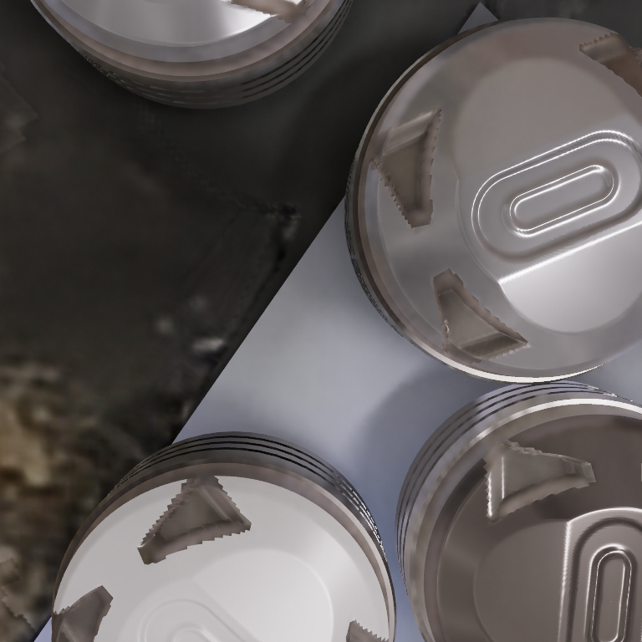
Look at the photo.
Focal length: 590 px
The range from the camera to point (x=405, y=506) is 5.9in.
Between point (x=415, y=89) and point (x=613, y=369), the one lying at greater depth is point (x=613, y=369).
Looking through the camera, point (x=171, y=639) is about 4.9in away.
